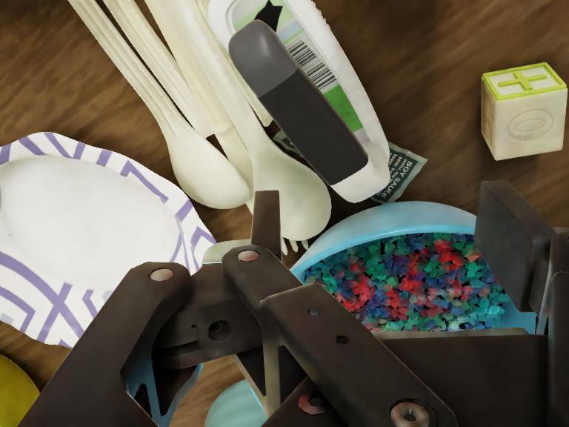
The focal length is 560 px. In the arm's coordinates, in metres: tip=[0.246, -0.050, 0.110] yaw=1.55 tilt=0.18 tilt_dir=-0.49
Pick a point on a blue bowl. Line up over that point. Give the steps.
Blue bowl: pixel (459, 220)
Spot straight below the gripper: (361, 104)
Error right in the picture: about 0.042 m
Error up in the picture: about -0.044 m
Picture right, in the arm's axes = (cos(yaw), sin(yaw)) = (cos(1.55), sin(1.55)) = (0.021, 1.000)
Picture up, in the arm's axes = (-sin(yaw), cos(yaw)) = (-1.000, 0.021)
Move = error right * picture right + error up * picture up = 0.042 * (0.021, 1.000) + (-0.044) * (-1.000, 0.021) = (0.045, 0.041) m
New position = tip + move = (0.246, -0.050) + (0.045, 0.041) = (0.291, -0.009) m
Length of the move = sqrt(0.045^2 + 0.041^2) = 0.061 m
Lined up before moving (within 0.02 m)? 0.061 >= 0.02, so no
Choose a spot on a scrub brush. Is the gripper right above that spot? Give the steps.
Scrub brush: pixel (298, 79)
Spot straight below the gripper: (361, 104)
Error right in the picture: about -0.026 m
Error up in the picture: about 0.025 m
Picture right, in the arm's axes = (cos(yaw), sin(yaw)) = (cos(1.55), sin(1.55)) = (0.021, 1.000)
Picture up, in the arm's axes = (-sin(yaw), cos(yaw)) = (-1.000, 0.021)
Move = error right * picture right + error up * picture up = -0.026 * (0.021, 1.000) + 0.025 * (-1.000, 0.021) = (-0.026, -0.025) m
New position = tip + move = (0.246, -0.050) + (-0.026, -0.025) = (0.220, -0.075) m
Length of the move = sqrt((-0.026)^2 + (-0.025)^2) = 0.036 m
Lined up (within 0.02 m)? 0.036 >= 0.02, so no
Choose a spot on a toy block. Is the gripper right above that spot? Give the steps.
Toy block: pixel (520, 97)
Spot straight below the gripper: (361, 104)
Error right in the picture: about 0.066 m
Error up in the picture: about 0.001 m
Picture right, in the arm's axes = (cos(yaw), sin(yaw)) = (cos(1.55), sin(1.55)) = (0.021, 1.000)
Picture up, in the arm's axes = (-sin(yaw), cos(yaw)) = (-1.000, 0.021)
Move = error right * picture right + error up * picture up = 0.066 * (0.021, 1.000) + 0.001 * (-1.000, 0.021) = (0.000, 0.066) m
New position = tip + move = (0.246, -0.050) + (0.000, 0.066) = (0.246, 0.016) m
Length of the move = sqrt(0.000^2 + 0.066^2) = 0.066 m
Lined up (within 0.02 m)? 0.066 >= 0.02, so no
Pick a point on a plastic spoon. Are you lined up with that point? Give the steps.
Plastic spoon: pixel (196, 165)
Spot straight below the gripper: (361, 104)
Error right in the picture: about -0.079 m
Error up in the picture: about -0.040 m
Picture right, in the arm's axes = (cos(yaw), sin(yaw)) = (cos(1.55), sin(1.55)) = (0.021, 1.000)
Picture up, in the arm's axes = (-sin(yaw), cos(yaw)) = (-1.000, 0.021)
Move = error right * picture right + error up * picture up = -0.079 * (0.021, 1.000) + (-0.040) * (-1.000, 0.021) = (0.038, -0.080) m
New position = tip + move = (0.246, -0.050) + (0.038, -0.080) = (0.284, -0.130) m
Length of the move = sqrt(0.038^2 + (-0.080)^2) = 0.089 m
Lined up (within 0.02 m)? 0.089 >= 0.02, so no
